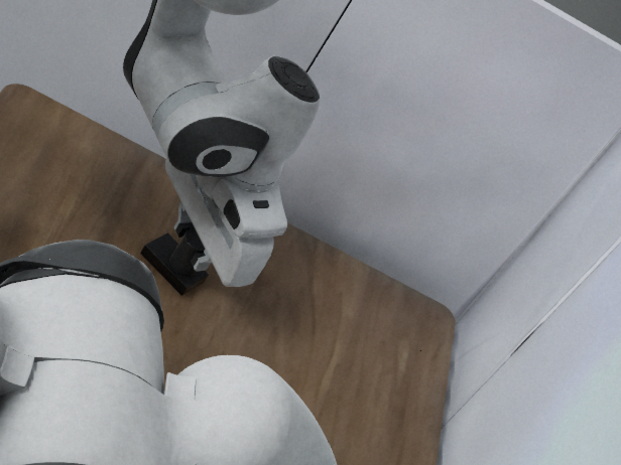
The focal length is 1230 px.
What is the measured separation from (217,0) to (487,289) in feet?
2.426

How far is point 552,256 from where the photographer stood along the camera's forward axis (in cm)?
155.6

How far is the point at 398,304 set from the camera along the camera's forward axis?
5.629 feet

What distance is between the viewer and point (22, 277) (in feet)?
2.436

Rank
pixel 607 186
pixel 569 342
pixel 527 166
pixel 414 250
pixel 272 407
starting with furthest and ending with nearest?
pixel 414 250, pixel 527 166, pixel 607 186, pixel 569 342, pixel 272 407

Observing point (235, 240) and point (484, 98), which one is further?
point (484, 98)

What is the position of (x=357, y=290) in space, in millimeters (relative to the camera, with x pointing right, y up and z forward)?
(64, -80, 1694)

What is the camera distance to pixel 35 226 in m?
1.492

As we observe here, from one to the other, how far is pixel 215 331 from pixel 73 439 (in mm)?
832

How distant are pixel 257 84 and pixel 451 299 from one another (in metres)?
0.579

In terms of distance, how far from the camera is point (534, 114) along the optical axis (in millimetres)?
1559

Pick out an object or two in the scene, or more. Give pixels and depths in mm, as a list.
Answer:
- dark grey peg [179,259]: 1515 mm

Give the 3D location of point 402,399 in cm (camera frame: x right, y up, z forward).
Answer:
(11.9, -21.5, 159.3)

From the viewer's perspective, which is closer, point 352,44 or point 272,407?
point 272,407

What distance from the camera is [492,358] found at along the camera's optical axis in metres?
1.576

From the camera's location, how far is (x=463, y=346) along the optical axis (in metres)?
1.703

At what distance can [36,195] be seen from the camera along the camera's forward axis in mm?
1528

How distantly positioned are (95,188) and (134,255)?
0.368 feet
